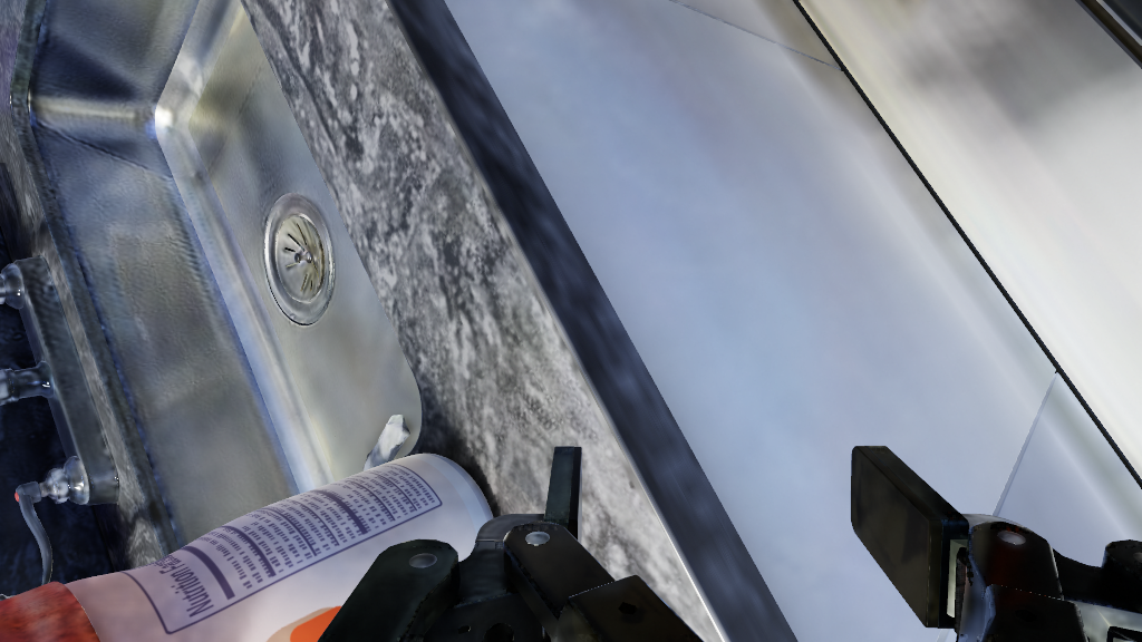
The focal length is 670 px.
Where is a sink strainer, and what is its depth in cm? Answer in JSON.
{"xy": [308, 269], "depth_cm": 64.8}
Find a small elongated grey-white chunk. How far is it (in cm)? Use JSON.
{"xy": [396, 427], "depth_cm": 55.6}
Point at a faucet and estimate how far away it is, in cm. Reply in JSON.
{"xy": [45, 338], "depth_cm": 60.2}
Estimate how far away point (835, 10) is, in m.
0.95
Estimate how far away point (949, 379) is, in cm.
55.4
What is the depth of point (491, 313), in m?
0.27
